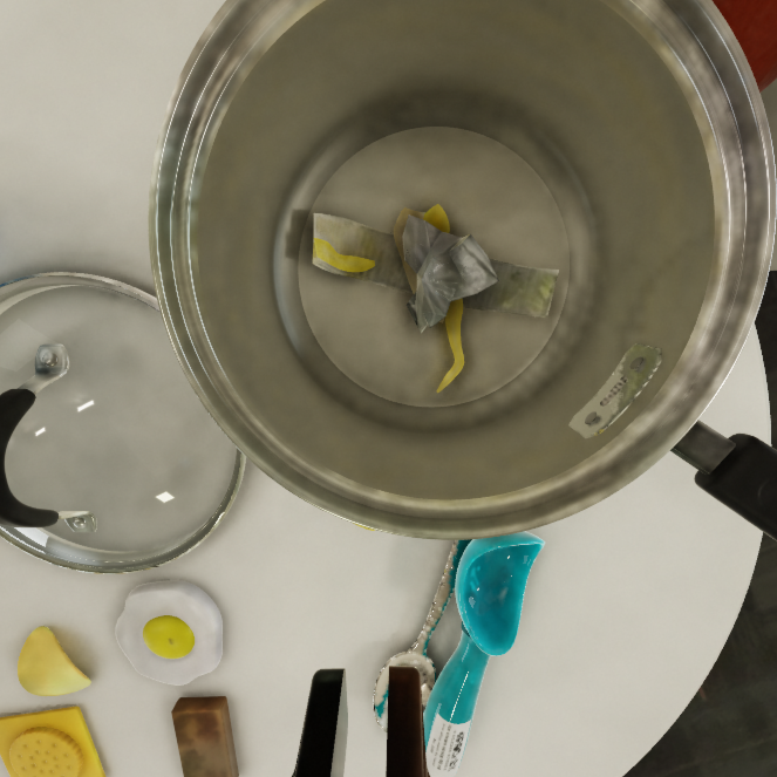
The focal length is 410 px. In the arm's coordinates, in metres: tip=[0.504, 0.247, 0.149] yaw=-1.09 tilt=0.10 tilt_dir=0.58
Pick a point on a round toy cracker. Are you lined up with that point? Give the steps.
Round toy cracker: pixel (48, 758)
Going straight down, the gripper lands at: (387, 465)
Offset right in the picture ≈ -0.225 m
Offset up in the picture ≈ -0.207 m
Picture right, in the arm's axes = (cos(yaw), sin(yaw)) = (cos(-1.09), sin(-1.09)) = (0.462, -0.887)
Picture up, in the arm's axes = (-sin(yaw), cos(yaw)) = (0.887, 0.462)
Move = offset right × picture right + offset up × picture up = -0.225 × (0.462, -0.887) + (-0.207) × (0.887, 0.462) = (-0.288, 0.104) m
New position = tip + move = (0.504, 0.247) + (-0.288, 0.104) = (0.216, 0.351) m
Distance to move = √((-0.288)² + 0.104²) = 0.306 m
Lined up (within 0.02 m)? 0.306 ≥ 0.02, so no
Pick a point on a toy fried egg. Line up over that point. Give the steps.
Toy fried egg: pixel (167, 614)
Going straight down, the gripper lands at: (387, 465)
Offset right in the picture ≈ -0.133 m
Offset up in the picture ≈ -0.095 m
Picture right, in the arm's axes = (cos(yaw), sin(yaw)) = (cos(-1.09), sin(-1.09)) = (0.462, -0.887)
Picture up, in the arm's axes = (-sin(yaw), cos(yaw)) = (0.887, 0.462)
Move = offset right × picture right + offset up × picture up = -0.133 × (0.462, -0.887) + (-0.095) × (0.887, 0.462) = (-0.146, 0.074) m
New position = tip + move = (0.504, 0.247) + (-0.146, 0.074) = (0.358, 0.321) m
Distance to move = √((-0.146)² + 0.074²) = 0.164 m
Lined up before moving (within 0.02 m)? 0.164 ≥ 0.02, so no
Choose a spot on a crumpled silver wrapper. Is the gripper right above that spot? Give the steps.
Crumpled silver wrapper: pixel (449, 271)
Going straight down, the gripper lands at: (387, 465)
Offset right in the picture ≈ 0.029 m
Offset up in the picture ≈ 0.105 m
Picture right, in the arm's axes = (cos(yaw), sin(yaw)) = (cos(-1.09), sin(-1.09)) = (0.462, -0.887)
Picture up, in the arm's axes = (-sin(yaw), cos(yaw)) = (0.887, 0.462)
Move = offset right × picture right + offset up × picture up = 0.029 × (0.462, -0.887) + 0.105 × (0.887, 0.462) = (0.107, 0.023) m
New position = tip + move = (0.504, 0.247) + (0.107, 0.023) = (0.611, 0.270) m
Distance to move = √(0.107² + 0.023²) = 0.109 m
Lined up (within 0.02 m)? 0.109 ≥ 0.02, so no
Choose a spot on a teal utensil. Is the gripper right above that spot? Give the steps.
Teal utensil: pixel (448, 714)
Going straight down, the gripper lands at: (387, 465)
Offset right in the picture ≈ 0.036 m
Offset up in the picture ≈ -0.143 m
Picture right, in the arm's axes = (cos(yaw), sin(yaw)) = (cos(-1.09), sin(-1.09)) = (0.462, -0.887)
Picture up, in the arm's axes = (-sin(yaw), cos(yaw)) = (0.887, 0.462)
Move = offset right × picture right + offset up × picture up = 0.036 × (0.462, -0.887) + (-0.143) × (0.887, 0.462) = (-0.110, -0.098) m
New position = tip + move = (0.504, 0.247) + (-0.110, -0.098) = (0.394, 0.149) m
Distance to move = √((-0.110)² + (-0.098)²) = 0.147 m
Lined up (within 0.02 m)? 0.147 ≥ 0.02, so no
